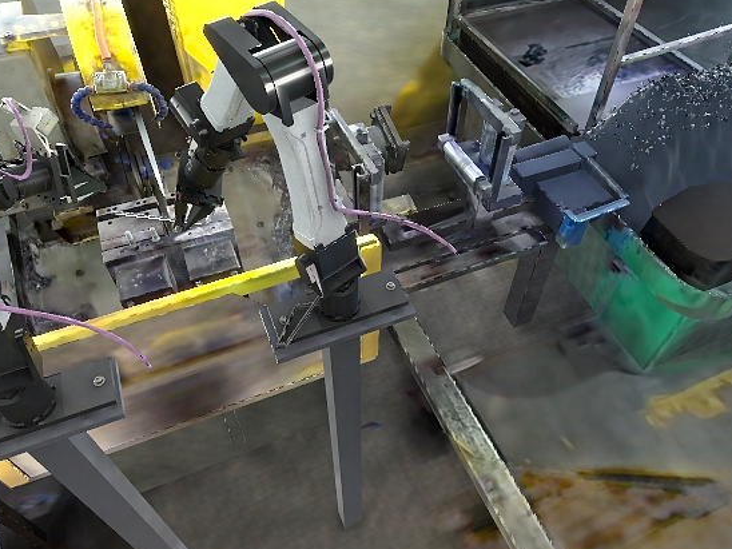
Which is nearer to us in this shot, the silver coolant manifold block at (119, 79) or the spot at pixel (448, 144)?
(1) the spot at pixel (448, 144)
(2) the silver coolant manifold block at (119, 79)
2
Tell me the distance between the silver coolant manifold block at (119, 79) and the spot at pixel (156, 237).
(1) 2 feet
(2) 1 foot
2
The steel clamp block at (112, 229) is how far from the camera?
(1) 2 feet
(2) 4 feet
2
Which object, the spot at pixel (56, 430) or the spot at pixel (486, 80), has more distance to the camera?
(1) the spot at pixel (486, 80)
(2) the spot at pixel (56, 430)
1
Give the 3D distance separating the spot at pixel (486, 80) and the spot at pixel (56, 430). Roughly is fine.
6 feet
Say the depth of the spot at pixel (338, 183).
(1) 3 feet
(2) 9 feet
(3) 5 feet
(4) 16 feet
3
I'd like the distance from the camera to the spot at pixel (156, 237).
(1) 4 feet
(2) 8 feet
1
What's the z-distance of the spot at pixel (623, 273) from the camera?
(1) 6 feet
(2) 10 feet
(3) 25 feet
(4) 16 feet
1
